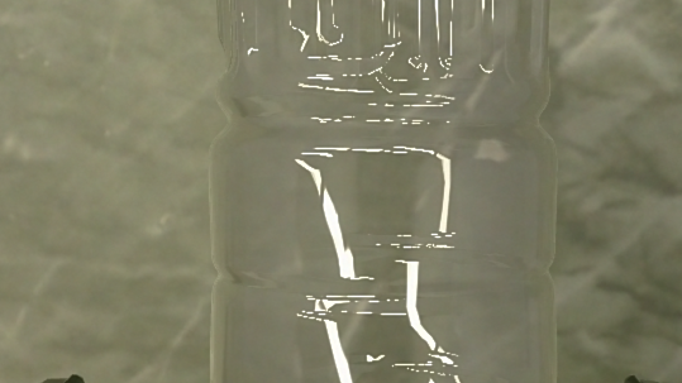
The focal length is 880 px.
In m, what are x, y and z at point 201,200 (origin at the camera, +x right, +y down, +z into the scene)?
(-0.031, 0.002, 0.202)

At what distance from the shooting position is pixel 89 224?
0.20 metres

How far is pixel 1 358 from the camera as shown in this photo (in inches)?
8.19

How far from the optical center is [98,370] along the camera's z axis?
0.21 meters

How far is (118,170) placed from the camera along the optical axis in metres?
0.20

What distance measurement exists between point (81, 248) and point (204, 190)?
3.0 centimetres

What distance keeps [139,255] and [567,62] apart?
4.15 inches

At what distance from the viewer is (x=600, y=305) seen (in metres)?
0.20

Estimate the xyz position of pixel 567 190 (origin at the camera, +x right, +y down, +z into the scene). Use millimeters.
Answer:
(51, 0, 194)

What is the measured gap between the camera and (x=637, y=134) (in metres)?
0.19

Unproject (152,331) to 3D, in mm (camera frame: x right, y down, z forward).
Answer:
(-42, 31, 205)

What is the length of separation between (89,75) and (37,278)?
0.05m

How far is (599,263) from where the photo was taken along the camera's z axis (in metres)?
0.20

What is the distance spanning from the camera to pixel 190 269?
203 millimetres

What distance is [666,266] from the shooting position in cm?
19.3
